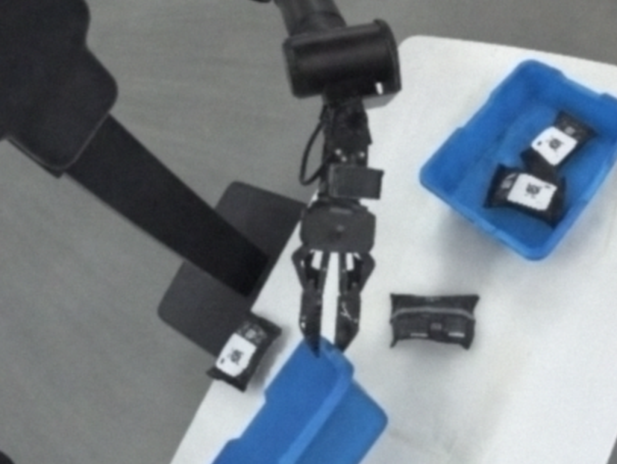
the black packet at 461,320 compared to the blue tray at 332,413, nearer: The blue tray.
which farther pixel 152,226 vs pixel 437,128: Pixel 152,226.
pixel 408,140 depth value: 0.798 meters.
sensor-to-pixel 143,429 distance: 1.648 meters.
pixel 162,452 depth value: 1.566 meters.
more distant of pixel 566,384 / pixel 434,202: Pixel 434,202.
